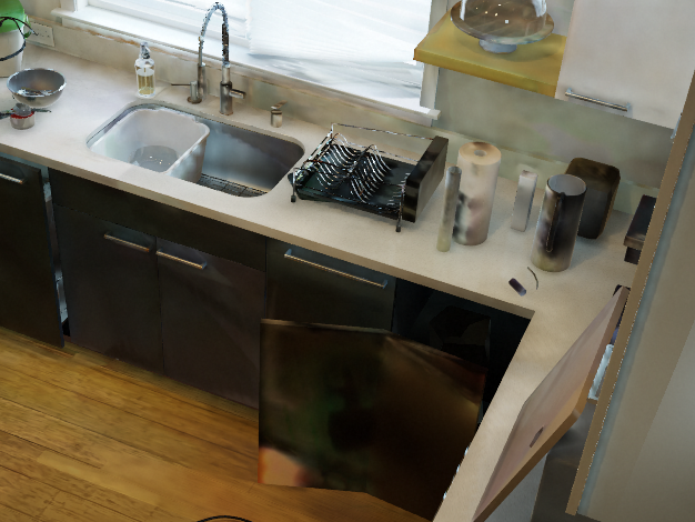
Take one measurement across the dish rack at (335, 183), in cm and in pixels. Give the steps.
Actual size ≈ 43.1 cm
Edge pixels: (300, 167), (437, 186)
Size in the image = sqrt((437 - 300)^2 + (186 - 167)^2) = 138 px
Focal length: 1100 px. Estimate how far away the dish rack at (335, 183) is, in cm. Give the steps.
Depth = focal length * actual size / size in the image = 1100 * 43.1 / 138 = 343.6 cm
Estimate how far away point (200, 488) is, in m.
3.744
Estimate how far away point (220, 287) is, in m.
3.624
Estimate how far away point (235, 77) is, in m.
3.861
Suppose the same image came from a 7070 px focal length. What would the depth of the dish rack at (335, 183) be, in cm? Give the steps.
Depth = focal length * actual size / size in the image = 7070 * 43.1 / 138 = 2208.1 cm
